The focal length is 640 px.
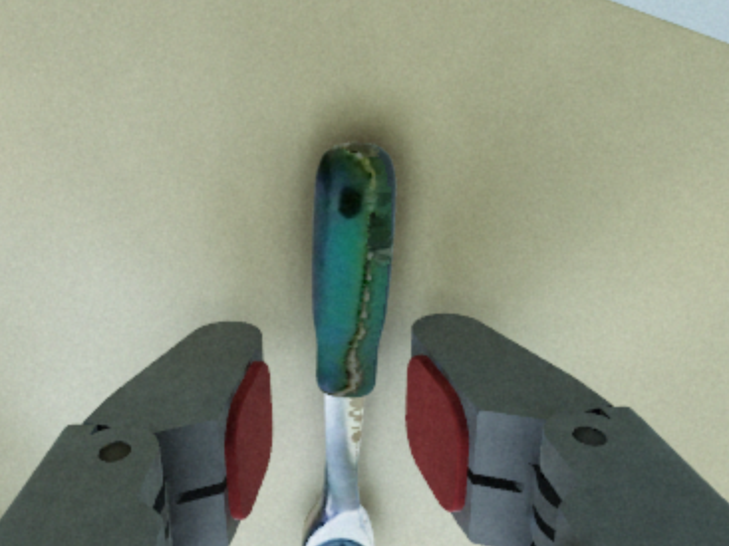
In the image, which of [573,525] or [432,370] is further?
[432,370]

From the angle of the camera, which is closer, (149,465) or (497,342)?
(149,465)

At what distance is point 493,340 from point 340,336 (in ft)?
0.13

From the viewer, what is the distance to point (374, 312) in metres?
0.17

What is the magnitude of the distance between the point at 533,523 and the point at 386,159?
8.7 cm

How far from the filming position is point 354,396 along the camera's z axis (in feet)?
0.61

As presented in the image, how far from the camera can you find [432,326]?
16.8cm

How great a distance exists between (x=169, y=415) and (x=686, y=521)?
9.2cm

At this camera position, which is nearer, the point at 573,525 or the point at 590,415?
the point at 573,525

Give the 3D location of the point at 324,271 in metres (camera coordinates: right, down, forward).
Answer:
(-0.011, -0.001, 0.169)

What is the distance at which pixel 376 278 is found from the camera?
171mm

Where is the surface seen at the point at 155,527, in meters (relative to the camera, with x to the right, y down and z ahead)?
(-0.033, 0.040, 0.100)

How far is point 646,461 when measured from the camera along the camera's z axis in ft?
0.39

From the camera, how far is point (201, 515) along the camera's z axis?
135 mm

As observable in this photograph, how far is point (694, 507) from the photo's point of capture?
4.25 inches

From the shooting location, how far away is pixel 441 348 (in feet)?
0.52

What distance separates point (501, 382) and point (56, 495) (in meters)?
0.09
